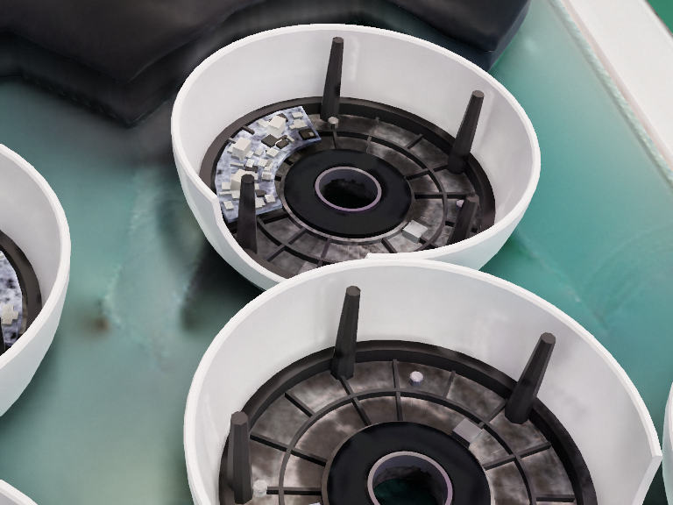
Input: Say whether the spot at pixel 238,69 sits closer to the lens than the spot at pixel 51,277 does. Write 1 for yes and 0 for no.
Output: 0
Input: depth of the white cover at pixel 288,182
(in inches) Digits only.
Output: 15
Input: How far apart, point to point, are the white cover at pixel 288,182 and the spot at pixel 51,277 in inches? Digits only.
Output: 4
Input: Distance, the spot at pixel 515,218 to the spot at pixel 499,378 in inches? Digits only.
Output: 2
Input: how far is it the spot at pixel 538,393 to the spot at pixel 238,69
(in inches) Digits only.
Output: 6
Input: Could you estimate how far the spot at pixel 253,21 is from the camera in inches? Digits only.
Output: 17
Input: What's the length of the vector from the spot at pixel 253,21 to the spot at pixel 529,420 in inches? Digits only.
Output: 8
